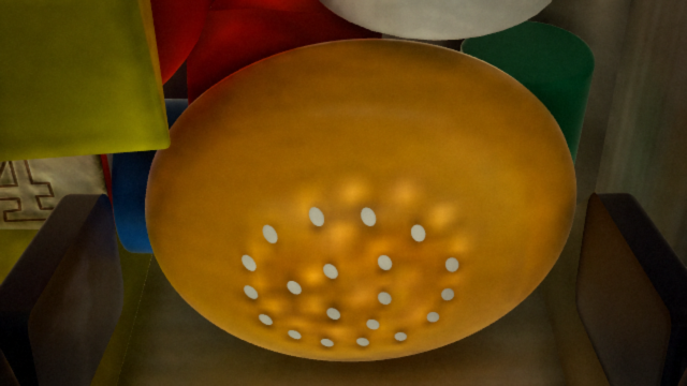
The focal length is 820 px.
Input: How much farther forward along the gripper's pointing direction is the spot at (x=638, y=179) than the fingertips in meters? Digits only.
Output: 0.008
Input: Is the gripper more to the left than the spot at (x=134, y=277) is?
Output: No.
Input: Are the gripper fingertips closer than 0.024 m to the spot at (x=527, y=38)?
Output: No.
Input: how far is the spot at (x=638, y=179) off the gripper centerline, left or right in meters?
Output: right 0.052
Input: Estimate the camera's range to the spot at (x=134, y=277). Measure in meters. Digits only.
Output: 0.167
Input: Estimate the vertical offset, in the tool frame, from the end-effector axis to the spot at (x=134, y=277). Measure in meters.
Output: down 0.023
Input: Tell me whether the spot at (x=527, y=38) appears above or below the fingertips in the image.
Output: Above.
